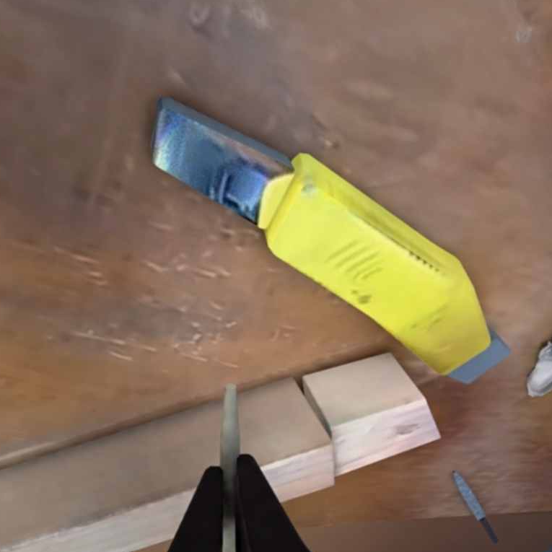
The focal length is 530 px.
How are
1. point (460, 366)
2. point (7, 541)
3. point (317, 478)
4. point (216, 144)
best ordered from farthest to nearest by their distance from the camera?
point (460, 366)
point (317, 478)
point (7, 541)
point (216, 144)

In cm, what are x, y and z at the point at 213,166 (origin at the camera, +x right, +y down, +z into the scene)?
(-1.7, -2.9, 14.2)

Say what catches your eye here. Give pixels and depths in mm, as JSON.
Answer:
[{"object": "yellow utility knife", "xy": [291, 218], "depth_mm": 154}, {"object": "small blue-grey hand file", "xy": [472, 500], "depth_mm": 343}]

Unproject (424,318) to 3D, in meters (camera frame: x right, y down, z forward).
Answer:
(0.055, 0.016, 0.199)

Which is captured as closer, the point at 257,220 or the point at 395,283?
the point at 257,220

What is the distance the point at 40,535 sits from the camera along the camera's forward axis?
6.71 inches

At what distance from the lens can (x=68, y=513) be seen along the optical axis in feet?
0.577

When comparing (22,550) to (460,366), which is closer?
(22,550)

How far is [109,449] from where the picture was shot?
0.196m

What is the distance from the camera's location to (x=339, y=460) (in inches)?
8.23

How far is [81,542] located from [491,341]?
0.177 metres

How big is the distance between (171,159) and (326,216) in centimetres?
4.8

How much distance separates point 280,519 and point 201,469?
11.6 centimetres

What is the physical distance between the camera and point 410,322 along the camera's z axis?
0.197 metres

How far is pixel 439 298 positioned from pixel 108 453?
135 millimetres

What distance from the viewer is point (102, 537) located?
0.181 meters

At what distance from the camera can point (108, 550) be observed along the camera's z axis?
190 millimetres

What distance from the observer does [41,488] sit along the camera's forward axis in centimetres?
18.5
